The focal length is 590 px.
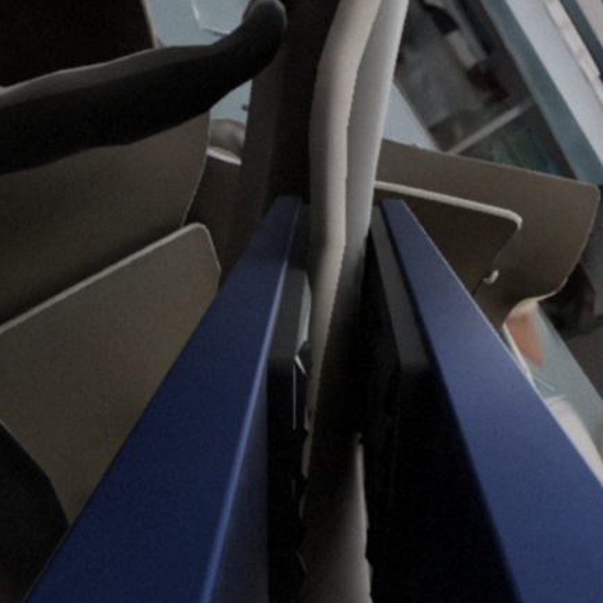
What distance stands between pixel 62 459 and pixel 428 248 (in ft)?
0.810

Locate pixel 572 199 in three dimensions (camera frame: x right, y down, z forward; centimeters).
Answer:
(19.9, -7.5, 42.3)

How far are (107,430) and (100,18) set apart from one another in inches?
7.45

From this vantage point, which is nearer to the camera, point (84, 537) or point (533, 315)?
point (84, 537)

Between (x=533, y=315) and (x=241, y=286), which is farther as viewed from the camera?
(x=533, y=315)

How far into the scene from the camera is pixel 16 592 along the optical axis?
9.2cm

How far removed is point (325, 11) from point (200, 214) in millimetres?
231

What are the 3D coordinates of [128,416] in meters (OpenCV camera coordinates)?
(-0.083, 0.055, 0.286)

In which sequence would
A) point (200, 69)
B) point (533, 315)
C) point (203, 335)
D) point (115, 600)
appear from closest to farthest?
point (115, 600) < point (203, 335) < point (200, 69) < point (533, 315)

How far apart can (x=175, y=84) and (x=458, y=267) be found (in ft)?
0.841

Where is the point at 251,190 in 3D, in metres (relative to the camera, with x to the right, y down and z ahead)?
(-0.016, -0.035, 0.189)

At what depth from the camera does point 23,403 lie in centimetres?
25.7

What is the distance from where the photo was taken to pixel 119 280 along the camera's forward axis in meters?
0.283

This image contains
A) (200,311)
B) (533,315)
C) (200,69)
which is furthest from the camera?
(533,315)

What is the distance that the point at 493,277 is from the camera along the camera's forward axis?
0.449 metres

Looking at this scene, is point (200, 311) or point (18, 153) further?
point (200, 311)

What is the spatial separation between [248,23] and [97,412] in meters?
0.208

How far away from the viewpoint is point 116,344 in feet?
0.933

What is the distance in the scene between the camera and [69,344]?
26.9cm

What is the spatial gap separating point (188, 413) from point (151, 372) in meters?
0.273

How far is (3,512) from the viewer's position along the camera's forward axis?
95mm

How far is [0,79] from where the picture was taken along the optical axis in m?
0.296

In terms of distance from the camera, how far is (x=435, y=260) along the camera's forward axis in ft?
0.199
